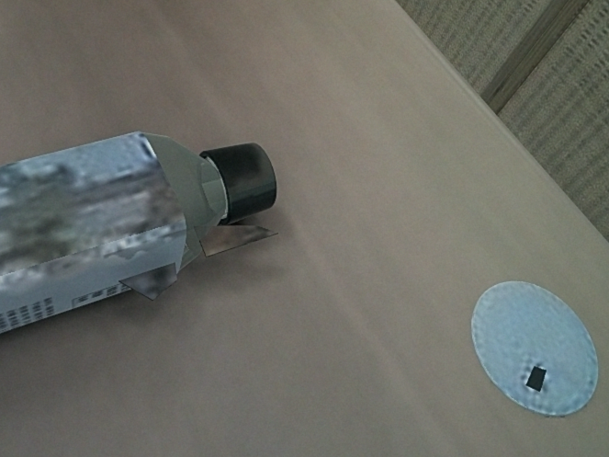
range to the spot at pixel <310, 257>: 30.1 centimetres
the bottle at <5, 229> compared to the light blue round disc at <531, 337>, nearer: the bottle
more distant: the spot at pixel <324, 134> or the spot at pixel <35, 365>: the spot at pixel <324, 134>
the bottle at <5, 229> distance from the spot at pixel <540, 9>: 116.4 centimetres
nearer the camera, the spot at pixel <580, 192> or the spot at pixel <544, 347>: the spot at pixel <544, 347>
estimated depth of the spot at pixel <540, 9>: 113.2 centimetres
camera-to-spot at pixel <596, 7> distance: 102.8 centimetres
